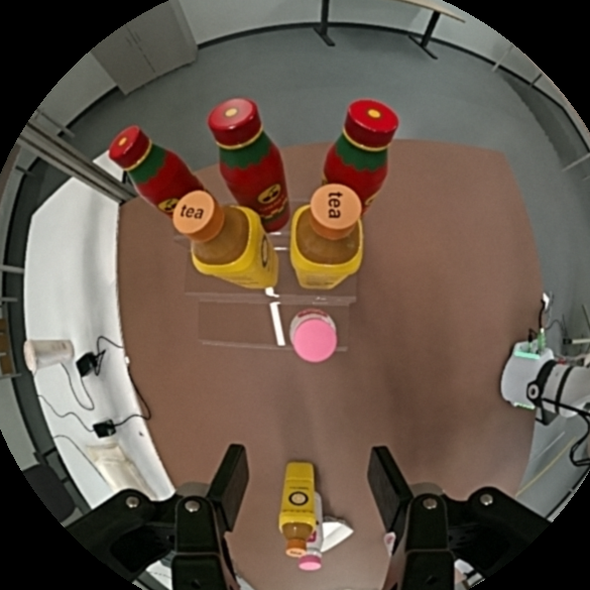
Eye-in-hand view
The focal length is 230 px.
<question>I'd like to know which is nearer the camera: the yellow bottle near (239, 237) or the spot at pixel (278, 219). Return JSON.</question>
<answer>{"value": "yellow bottle near (239, 237)"}</answer>
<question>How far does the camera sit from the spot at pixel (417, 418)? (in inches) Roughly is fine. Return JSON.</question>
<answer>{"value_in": 16}</answer>
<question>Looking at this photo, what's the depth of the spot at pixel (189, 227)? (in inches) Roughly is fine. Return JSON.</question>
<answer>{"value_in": 5}</answer>
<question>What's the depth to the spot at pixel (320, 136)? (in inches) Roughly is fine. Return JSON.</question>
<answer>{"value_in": 48}</answer>
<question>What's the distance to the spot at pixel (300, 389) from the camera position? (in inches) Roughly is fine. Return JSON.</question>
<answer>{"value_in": 17}</answer>
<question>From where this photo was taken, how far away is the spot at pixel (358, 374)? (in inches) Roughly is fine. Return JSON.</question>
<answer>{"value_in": 16}</answer>
